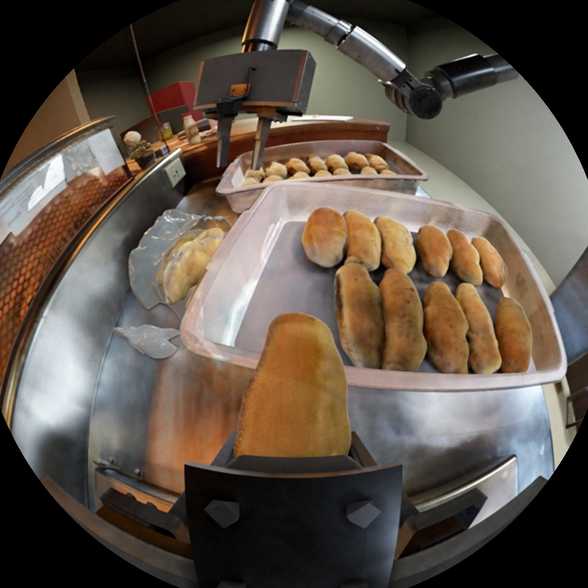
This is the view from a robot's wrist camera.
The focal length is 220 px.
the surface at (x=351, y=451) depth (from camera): 3 inches
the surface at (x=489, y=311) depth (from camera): 10 inches
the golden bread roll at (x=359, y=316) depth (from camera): 9 inches
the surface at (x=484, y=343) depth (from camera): 8 inches
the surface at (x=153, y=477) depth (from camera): 7 inches
